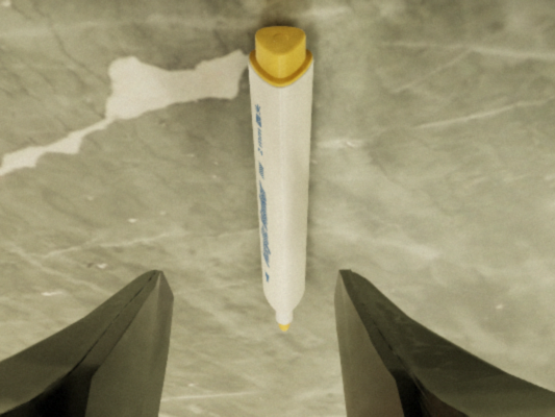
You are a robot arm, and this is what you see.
Q: Who is nearer to the camera, the white pen at (286, 106) or the point at (87, 296)?
A: white pen at (286, 106)
Q: Given the point at (178, 99) and the point at (20, 357), return the one closer to the camera.
A: point at (20, 357)
Q: From where the camera stands, is the point at (45, 7) or the point at (152, 115) closer?
A: point at (45, 7)
Q: How far away does the point at (35, 90) sit from the point where this was shot? Answer in inches. Digits only.
A: 5.8
Q: What is the distance between the camera and the point at (408, 334)? Answer in inches. Digits only.
A: 4.0
Q: Estimate the distance that separates the point at (45, 7) and the white pen at (286, 106). Answer in inches. Digits only.
A: 2.1
Q: How far is it from the point at (20, 357) over to the point at (152, 115)? Answer in inches. Digits only.
A: 2.9
Q: Kindly provide the distance between the point at (178, 99) and the point at (35, 90). Answer in inches. Digits only.
A: 1.3
